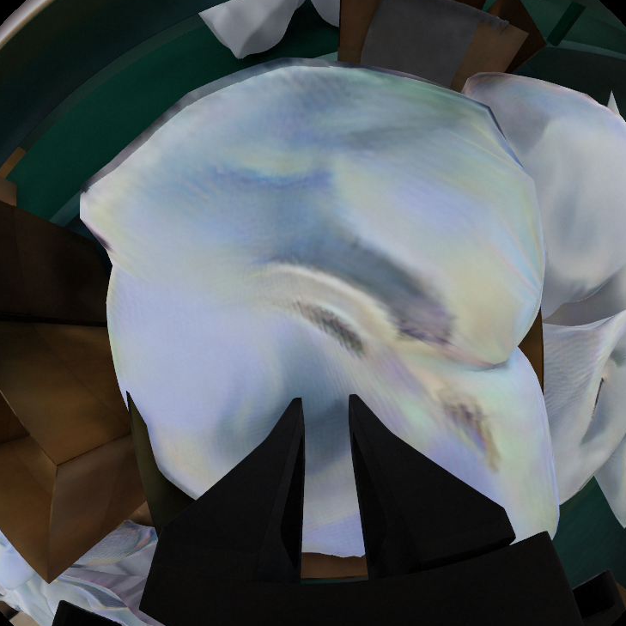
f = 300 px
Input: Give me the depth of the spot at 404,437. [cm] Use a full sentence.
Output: The depth of the spot at 404,437 is 10.8 cm.
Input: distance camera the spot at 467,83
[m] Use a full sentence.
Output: The distance between the lens and the spot at 467,83 is 0.154 m.
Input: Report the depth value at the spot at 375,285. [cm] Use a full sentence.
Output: In this image, the depth of the spot at 375,285 is roughly 11.3 cm.
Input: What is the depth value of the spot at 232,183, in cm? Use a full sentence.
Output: The spot at 232,183 is at a depth of 7.0 cm.
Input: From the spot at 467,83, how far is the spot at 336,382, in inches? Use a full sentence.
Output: Between the spot at 467,83 and the spot at 336,382, the distance is 9.1 in.
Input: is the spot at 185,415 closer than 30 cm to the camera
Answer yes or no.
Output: yes
